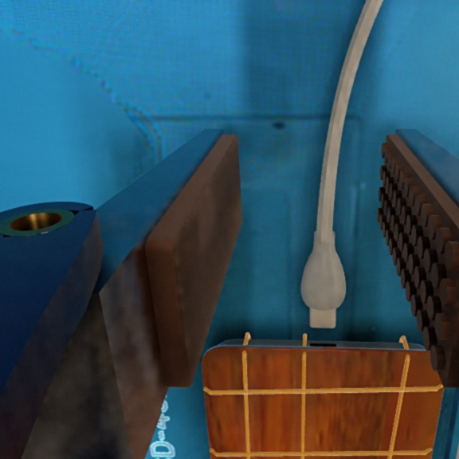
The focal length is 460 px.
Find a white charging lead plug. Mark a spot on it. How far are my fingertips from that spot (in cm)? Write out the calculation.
Where the fingertips would meet: pixel (309, 181), depth ≈ 10.0 cm
White charging lead plug: pixel (320, 287), depth ≈ 13.7 cm
Ahead = object depth - fingertip depth = 13.7 - 10.0 = 3.7 cm
Right of the fingertips ≈ 0.4 cm
Down from the fingertips ≈ 2.8 cm
Distance = sqrt(ahead^2 + right^2 + down^2) = sqrt(3.7^2 + 0.4^2 + 2.8^2) = 4.7 cm
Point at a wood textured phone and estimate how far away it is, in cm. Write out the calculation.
Location: (362, 367)
Edges: (321, 341), (321, 388)
Span in pixels = 388 - 341 = 47 px
True span ≈ 1.5 cm
Depth = focal length * true span / span in pixels = 460 * 1.5 / 47 = 14.7 cm
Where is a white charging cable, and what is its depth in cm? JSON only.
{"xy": [332, 162], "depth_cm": 12.5}
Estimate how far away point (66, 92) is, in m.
0.12
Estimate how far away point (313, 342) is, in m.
0.15
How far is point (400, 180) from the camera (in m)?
0.08
